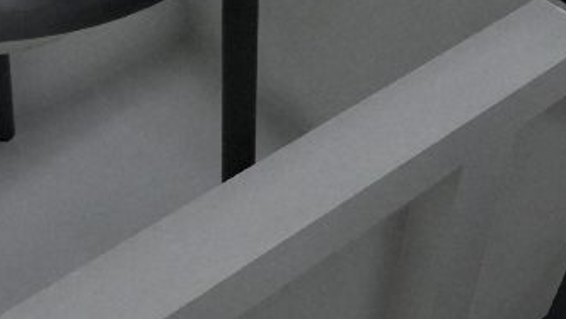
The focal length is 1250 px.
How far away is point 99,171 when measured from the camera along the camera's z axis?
0.304 m

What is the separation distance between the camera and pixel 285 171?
15.5 centimetres

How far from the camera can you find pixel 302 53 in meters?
0.306

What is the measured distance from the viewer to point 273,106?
322 mm

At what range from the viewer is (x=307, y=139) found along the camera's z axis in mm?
159

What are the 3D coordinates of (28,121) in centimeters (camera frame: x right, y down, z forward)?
(-6.3, -0.9, 31.4)

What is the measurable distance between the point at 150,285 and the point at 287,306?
0.140 feet

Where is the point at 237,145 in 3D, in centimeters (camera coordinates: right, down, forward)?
(-0.7, -0.2, 19.6)

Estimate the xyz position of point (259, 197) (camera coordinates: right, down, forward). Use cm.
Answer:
(-0.3, 0.5, 15.2)

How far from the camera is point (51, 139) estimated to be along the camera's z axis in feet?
1.020

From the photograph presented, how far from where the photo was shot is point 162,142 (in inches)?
12.29

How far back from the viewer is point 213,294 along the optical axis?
0.143m

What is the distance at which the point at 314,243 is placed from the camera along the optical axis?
0.501 feet
